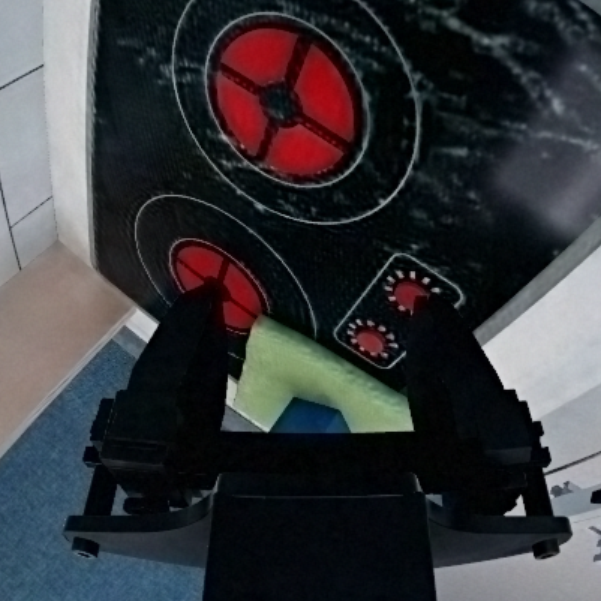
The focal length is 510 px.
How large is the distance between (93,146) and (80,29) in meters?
0.058

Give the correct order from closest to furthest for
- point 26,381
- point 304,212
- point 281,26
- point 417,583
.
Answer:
point 417,583
point 281,26
point 304,212
point 26,381

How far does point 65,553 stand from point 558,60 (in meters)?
0.491

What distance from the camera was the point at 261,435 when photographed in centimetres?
10.5

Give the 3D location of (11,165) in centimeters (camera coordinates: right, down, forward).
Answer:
(-15.5, -6.7, 23.4)

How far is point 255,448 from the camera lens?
105mm

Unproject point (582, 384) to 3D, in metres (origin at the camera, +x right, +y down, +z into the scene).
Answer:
(0.105, 0.034, 0.171)

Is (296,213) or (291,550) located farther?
(296,213)

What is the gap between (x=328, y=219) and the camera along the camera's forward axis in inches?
6.88

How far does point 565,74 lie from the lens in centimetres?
10.0

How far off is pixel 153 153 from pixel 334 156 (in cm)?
8.7

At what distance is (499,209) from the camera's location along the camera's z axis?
136mm

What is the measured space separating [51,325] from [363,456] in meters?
0.255

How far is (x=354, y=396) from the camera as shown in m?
0.226

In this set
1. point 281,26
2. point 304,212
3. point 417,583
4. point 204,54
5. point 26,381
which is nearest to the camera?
point 417,583

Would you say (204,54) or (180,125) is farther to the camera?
(180,125)

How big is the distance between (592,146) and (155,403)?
0.119 metres

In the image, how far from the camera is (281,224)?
189 millimetres

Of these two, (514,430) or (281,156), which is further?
(281,156)

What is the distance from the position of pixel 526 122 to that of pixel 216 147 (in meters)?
0.110

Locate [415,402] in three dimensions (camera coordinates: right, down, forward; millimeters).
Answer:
(27, 25, 119)

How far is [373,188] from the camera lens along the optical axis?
155 millimetres

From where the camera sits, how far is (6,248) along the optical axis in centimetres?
27.6
